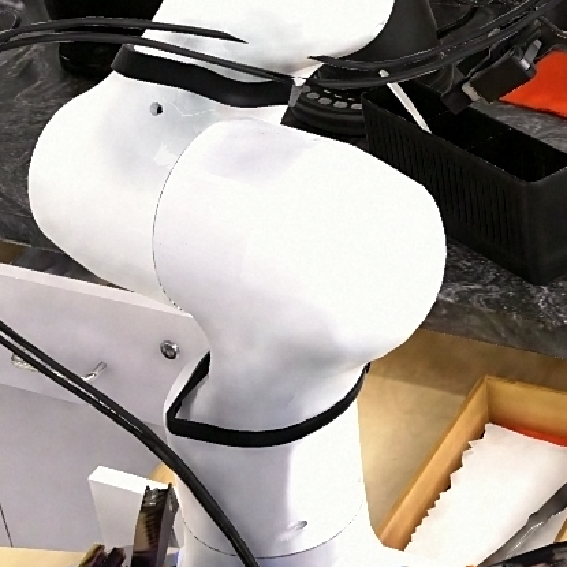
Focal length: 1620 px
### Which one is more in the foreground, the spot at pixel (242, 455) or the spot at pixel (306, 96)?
The closer one is the spot at pixel (242, 455).

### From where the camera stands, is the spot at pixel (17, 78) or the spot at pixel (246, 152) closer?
The spot at pixel (246, 152) is nearer.

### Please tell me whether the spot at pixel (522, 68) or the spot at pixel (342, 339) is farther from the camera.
That would be the spot at pixel (522, 68).

